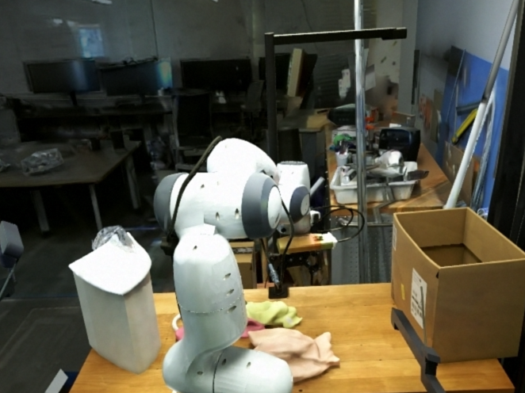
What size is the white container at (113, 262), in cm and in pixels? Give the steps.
Actual size ≈ 45.6 cm
Edge pixels: (101, 230), (139, 374)
Size in pixels = √((139 - 101)² + (374 - 230)²) = 149 px
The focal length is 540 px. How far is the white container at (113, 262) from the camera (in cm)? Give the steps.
Depth = focal length × actual size / size in pixels = 540 × 45.6 / 149 = 165.3 cm
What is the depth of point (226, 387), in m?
0.943
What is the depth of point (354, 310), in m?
1.804
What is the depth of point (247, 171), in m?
0.895
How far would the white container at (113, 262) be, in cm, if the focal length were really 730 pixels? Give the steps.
Depth = focal length × actual size / size in pixels = 730 × 45.6 / 149 = 223.4 cm
